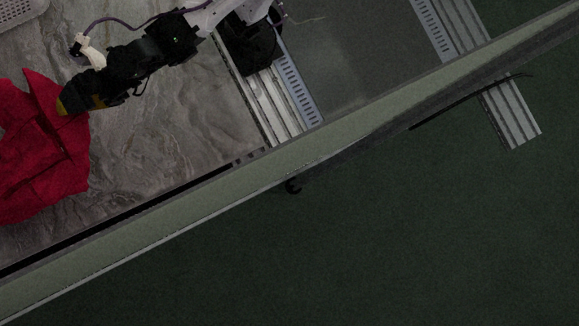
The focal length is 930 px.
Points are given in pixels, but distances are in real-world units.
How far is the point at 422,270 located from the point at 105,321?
0.959 m

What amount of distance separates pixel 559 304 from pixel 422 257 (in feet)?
1.576

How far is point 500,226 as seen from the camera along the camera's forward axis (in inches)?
115.54

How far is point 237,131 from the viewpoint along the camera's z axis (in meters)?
1.935

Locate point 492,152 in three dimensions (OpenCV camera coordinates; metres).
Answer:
(0.650, -0.034, 2.977)

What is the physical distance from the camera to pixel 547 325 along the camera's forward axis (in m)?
2.916

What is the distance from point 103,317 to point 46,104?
104.9 cm

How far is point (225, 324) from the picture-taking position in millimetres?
2637

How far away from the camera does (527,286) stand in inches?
115.03

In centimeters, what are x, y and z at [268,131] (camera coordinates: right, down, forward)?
(-4.4, -6.7, 195.6)

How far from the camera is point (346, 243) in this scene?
2782mm

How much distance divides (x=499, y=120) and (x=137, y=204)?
84.4 centimetres

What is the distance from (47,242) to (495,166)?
1.638 metres

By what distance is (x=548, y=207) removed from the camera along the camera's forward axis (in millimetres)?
2994

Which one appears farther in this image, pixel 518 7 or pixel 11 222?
pixel 518 7

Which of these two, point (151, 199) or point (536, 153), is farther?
point (536, 153)

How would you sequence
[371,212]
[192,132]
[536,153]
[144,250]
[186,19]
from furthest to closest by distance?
1. [536,153]
2. [371,212]
3. [144,250]
4. [192,132]
5. [186,19]

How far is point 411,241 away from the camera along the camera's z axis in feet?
9.324

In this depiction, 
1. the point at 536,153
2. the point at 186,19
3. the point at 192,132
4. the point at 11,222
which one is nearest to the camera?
the point at 186,19

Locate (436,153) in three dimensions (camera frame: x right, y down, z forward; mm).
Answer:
(462, -31, 2921)

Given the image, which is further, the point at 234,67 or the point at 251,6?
the point at 234,67

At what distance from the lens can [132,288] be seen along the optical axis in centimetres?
258.4

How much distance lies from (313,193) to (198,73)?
931 millimetres
